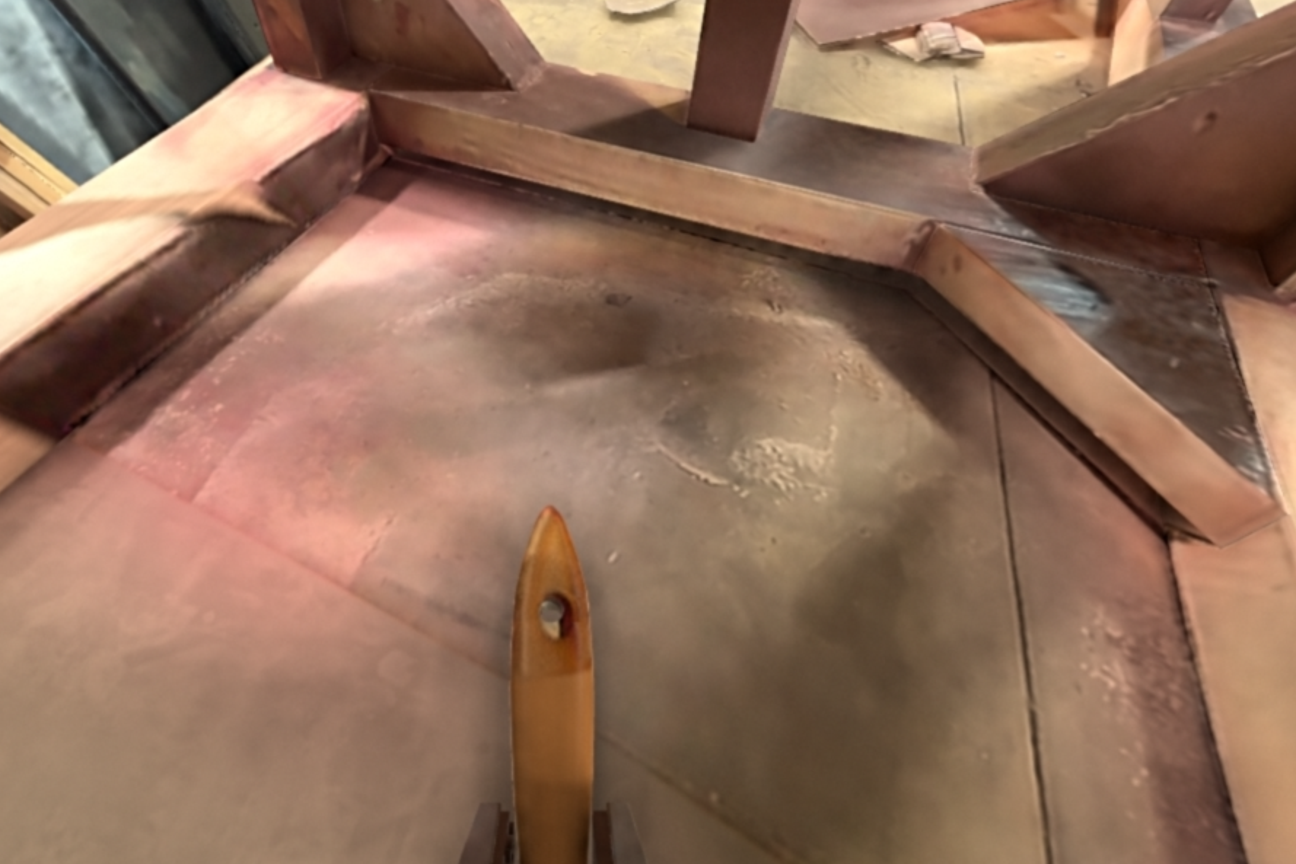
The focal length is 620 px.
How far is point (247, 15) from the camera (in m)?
0.93
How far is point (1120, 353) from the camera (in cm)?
19.0
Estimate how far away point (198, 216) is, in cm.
23.3
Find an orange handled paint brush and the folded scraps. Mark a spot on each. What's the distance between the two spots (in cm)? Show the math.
Orange handled paint brush: pixel (559, 818), depth: about 13.1 cm
Folded scraps: pixel (927, 42), depth: about 38.3 cm
Offset across the image: about 39.4 cm
Depth offset = 38.3 - 13.1 = 25.2 cm
Straight-line distance = sqrt(offset across the image^2 + depth offset^2) = sqrt(39.4^2 + 25.2^2) = 46.8 cm
